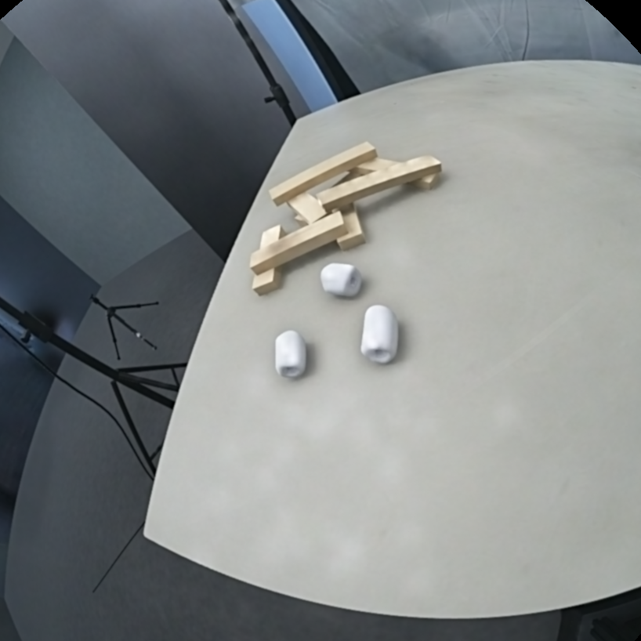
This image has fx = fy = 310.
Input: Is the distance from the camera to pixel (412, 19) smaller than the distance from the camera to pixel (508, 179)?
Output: no
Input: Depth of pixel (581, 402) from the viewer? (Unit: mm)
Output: 91 mm
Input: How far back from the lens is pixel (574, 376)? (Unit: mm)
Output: 98 mm
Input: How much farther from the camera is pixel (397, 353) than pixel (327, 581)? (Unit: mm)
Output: 53 mm
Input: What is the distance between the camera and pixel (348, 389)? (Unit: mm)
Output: 146 mm
